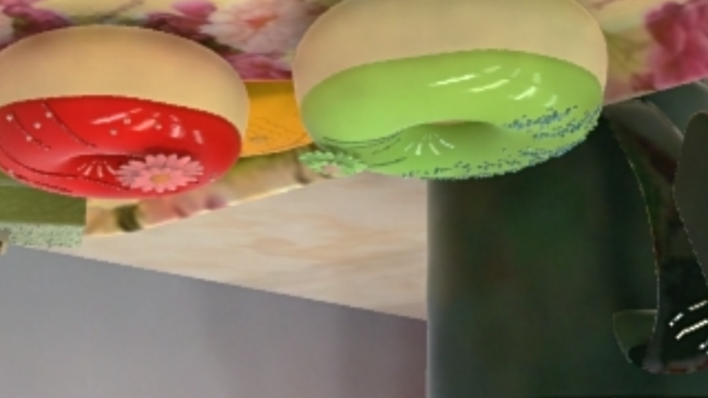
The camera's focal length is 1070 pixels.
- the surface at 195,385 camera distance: 58 centimetres
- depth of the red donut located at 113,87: 24 centimetres
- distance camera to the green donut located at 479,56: 22 centimetres
